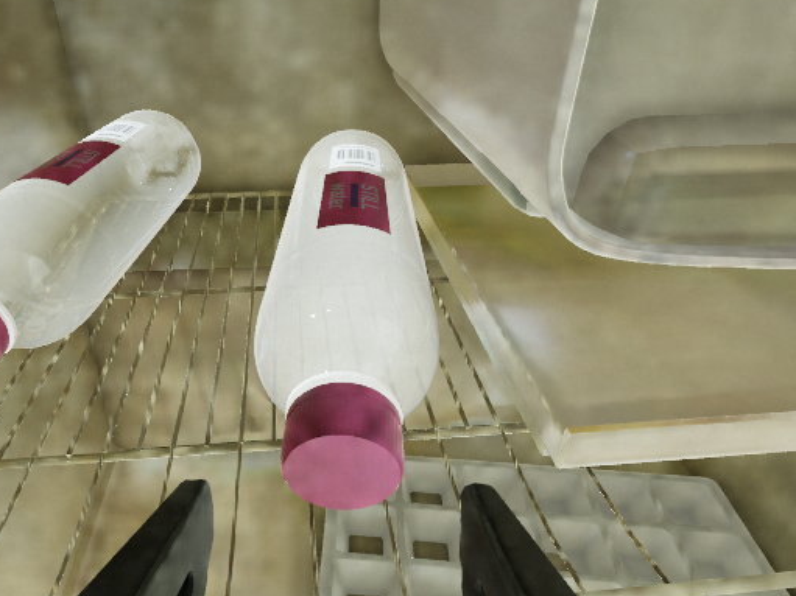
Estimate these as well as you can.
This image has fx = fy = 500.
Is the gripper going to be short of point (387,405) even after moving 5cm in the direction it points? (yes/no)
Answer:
No
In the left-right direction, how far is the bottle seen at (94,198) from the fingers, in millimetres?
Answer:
104 left
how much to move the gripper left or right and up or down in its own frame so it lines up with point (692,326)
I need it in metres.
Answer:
0.15 right / 0.03 down
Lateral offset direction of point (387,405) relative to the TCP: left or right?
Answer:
right
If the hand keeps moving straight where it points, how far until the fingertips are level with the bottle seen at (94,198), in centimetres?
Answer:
13
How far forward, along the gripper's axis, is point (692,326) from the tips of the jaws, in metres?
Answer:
0.11
